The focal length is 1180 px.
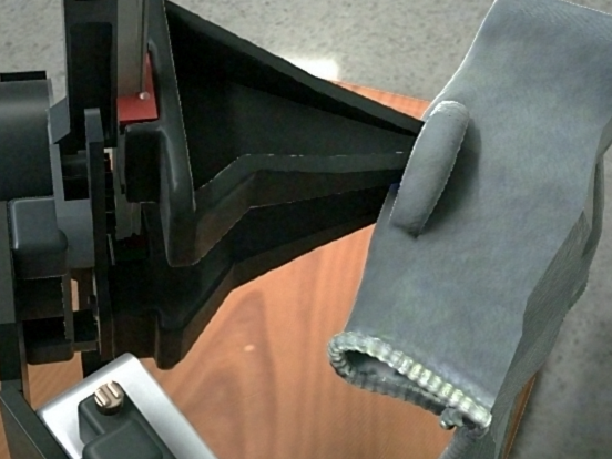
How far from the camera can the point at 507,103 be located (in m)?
0.307

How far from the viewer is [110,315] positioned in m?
0.289

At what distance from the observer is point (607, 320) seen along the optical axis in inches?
19.09

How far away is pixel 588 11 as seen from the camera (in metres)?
0.323

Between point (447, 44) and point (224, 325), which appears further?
point (447, 44)

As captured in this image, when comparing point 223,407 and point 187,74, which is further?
point 223,407

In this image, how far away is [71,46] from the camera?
0.774 ft

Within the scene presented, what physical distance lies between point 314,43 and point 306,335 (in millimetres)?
192

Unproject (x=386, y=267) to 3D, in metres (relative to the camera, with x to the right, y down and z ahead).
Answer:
(0.019, 0.009, 0.283)

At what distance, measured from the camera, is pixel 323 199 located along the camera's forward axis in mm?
301

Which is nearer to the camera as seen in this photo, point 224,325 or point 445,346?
point 445,346

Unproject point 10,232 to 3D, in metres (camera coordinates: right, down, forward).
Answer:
(-0.061, 0.001, 0.244)

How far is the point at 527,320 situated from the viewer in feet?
1.012

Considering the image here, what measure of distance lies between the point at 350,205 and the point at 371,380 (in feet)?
0.151

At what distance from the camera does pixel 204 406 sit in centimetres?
45.9

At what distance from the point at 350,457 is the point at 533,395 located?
0.081 meters

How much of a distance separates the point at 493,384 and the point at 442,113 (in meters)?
0.065
